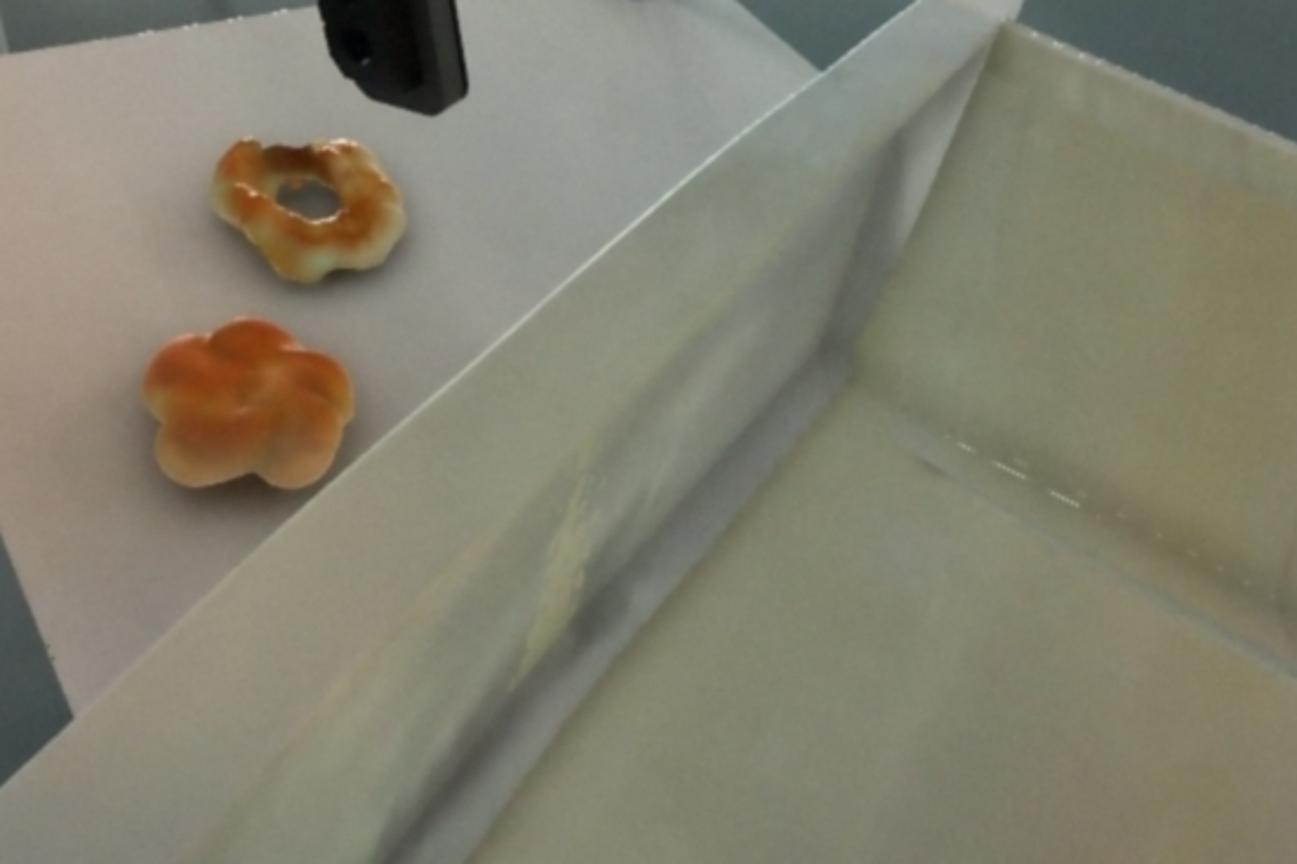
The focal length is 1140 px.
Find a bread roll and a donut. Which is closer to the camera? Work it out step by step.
Bread roll: at (274, 417), depth ≈ 50.0 cm
Donut: at (368, 210), depth ≈ 62.6 cm
Compare the depths: 50.0 < 62.6
Closer to the camera: bread roll
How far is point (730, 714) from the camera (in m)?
0.312
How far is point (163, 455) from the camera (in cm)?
49.1
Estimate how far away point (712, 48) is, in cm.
85.5
